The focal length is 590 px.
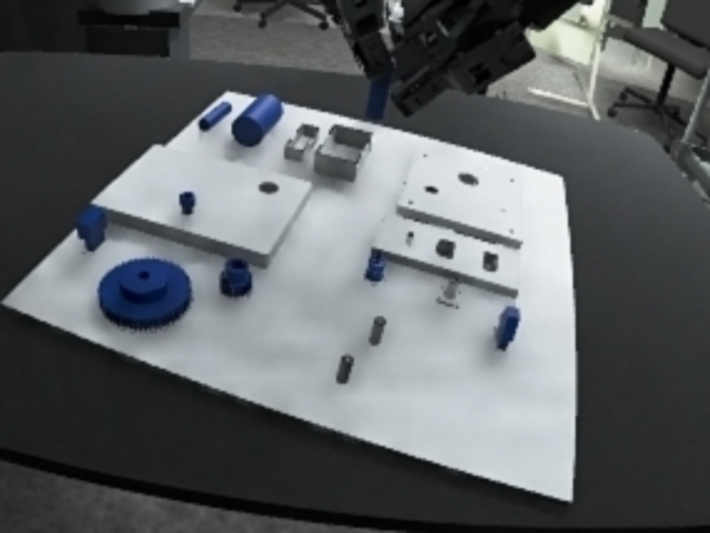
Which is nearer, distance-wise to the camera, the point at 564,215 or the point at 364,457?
the point at 364,457

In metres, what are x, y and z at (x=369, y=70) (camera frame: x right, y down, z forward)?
(0.014, -0.141, 0.417)

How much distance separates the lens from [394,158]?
1.889 feet

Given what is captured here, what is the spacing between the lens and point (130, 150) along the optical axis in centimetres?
53.1

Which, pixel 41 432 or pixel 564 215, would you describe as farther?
pixel 564 215

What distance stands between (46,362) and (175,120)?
33.8cm

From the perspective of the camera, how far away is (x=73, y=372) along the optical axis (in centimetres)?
32.6

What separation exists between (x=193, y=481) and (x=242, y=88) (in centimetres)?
50.5

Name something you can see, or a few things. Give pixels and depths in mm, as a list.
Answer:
- large blue gear (148, 297): 356 mm
- white task board (315, 240): 455 mm

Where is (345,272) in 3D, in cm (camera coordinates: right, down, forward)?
(-0.7, 0.4, 43.1)

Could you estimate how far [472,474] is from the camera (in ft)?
1.044

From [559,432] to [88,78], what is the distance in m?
0.639

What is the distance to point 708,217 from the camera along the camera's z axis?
0.625 m

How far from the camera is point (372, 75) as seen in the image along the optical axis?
0.420 meters

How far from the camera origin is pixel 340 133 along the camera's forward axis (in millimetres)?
573

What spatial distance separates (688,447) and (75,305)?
1.425 feet

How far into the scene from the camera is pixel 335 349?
0.372 metres
